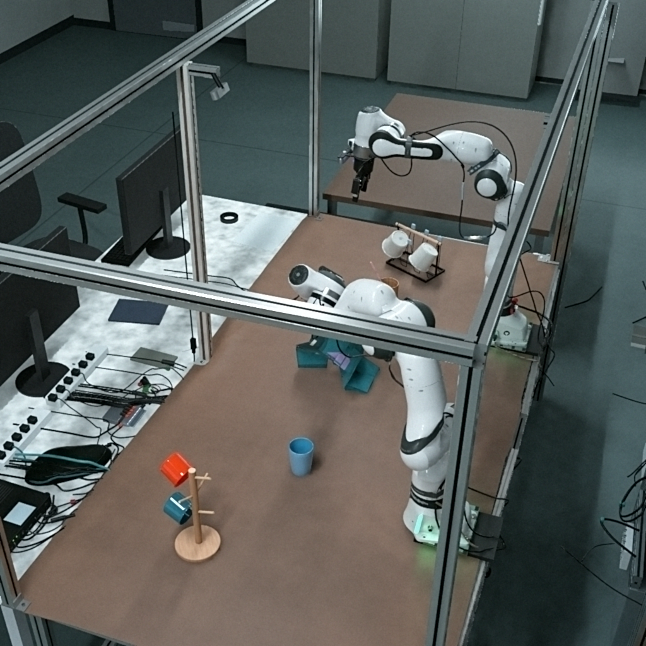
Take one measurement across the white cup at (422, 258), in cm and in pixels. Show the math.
Physical size ≈ 11.9 cm
Endpoints: (414, 267), (433, 247)
Size in the image = √((433 - 414)² + (267 - 247)²) = 28 px
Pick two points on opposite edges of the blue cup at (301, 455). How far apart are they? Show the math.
Physical size ≈ 12.3 cm
Endpoints: (301, 437), (301, 476)
Size in the image = 476 - 437 = 39 px
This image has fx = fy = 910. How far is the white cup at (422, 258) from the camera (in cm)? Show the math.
Distance from the camera = focal length · physical size / size in the image = 910 · 11.9 / 28 = 386.8 cm
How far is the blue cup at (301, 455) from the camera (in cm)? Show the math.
Distance from the camera = focal length · physical size / size in the image = 910 · 12.3 / 39 = 287.0 cm
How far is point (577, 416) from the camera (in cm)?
434.7
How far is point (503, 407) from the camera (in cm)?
321.9
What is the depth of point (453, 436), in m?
1.66
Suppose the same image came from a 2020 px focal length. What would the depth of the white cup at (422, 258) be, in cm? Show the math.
Distance from the camera = focal length · physical size / size in the image = 2020 · 11.9 / 28 = 858.5 cm
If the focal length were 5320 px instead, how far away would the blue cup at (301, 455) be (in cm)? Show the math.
Distance from the camera = focal length · physical size / size in the image = 5320 · 12.3 / 39 = 1677.8 cm
